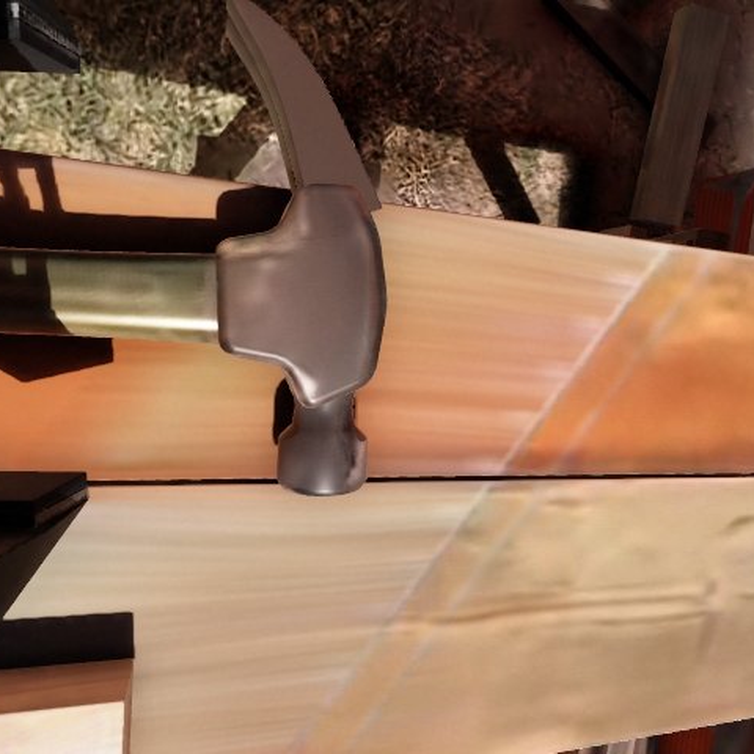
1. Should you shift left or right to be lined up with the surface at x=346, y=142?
right
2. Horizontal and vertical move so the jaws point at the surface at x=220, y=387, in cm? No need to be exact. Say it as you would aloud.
two centimetres right; three centimetres down
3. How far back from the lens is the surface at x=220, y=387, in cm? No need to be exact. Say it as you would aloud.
nineteen centimetres
